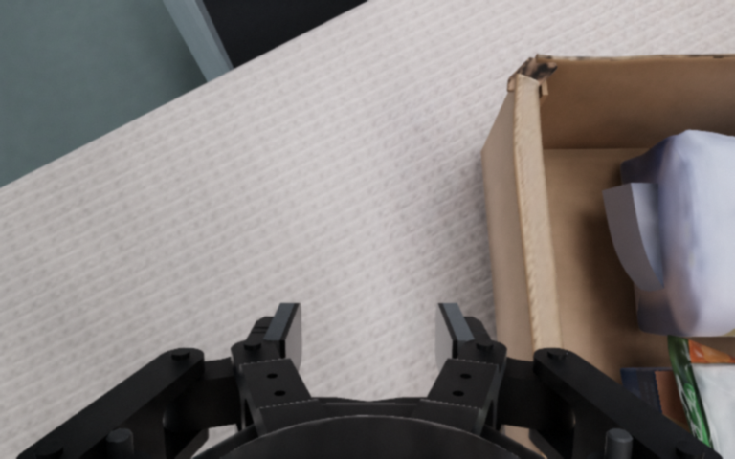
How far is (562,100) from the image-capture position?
308mm

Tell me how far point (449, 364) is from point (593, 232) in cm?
24.9

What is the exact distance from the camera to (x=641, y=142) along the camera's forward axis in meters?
0.365

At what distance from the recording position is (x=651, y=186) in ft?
1.001

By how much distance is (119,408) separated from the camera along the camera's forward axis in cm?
13.5

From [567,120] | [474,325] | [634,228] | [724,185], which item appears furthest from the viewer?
[567,120]

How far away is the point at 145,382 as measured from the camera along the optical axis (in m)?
0.148

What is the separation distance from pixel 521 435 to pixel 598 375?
0.145 metres

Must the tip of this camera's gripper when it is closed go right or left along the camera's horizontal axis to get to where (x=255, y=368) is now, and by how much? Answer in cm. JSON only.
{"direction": "left", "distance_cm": 2.7}

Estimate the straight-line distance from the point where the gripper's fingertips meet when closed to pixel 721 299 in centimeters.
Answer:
15.3

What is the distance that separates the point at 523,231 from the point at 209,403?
145 millimetres

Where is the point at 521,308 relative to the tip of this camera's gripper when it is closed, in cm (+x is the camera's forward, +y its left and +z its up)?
(5.3, -6.6, 0.2)

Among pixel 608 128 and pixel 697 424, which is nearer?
pixel 697 424

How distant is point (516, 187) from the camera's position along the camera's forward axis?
0.256 m

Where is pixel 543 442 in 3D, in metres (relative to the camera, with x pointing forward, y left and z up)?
(0.160, -0.046, -0.056)

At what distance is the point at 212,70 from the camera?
0.786 metres

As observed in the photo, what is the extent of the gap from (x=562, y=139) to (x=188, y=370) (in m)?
0.274

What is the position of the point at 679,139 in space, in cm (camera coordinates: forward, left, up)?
(28.6, -14.6, 4.2)

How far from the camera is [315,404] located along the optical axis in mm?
122

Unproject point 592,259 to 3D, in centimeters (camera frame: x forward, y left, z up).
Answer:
(36.1, -13.3, -1.8)

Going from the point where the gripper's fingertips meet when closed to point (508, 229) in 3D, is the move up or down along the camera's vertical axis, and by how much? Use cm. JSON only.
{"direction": "up", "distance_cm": 3.6}

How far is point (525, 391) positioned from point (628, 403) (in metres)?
0.029

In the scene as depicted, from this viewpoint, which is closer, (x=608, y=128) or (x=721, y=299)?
(x=721, y=299)

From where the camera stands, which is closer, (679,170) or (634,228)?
(679,170)

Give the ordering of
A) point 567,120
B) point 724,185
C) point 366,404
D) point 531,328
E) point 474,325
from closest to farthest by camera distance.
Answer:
point 366,404
point 474,325
point 531,328
point 724,185
point 567,120

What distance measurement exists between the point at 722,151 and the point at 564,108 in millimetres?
77

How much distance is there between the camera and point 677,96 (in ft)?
0.998
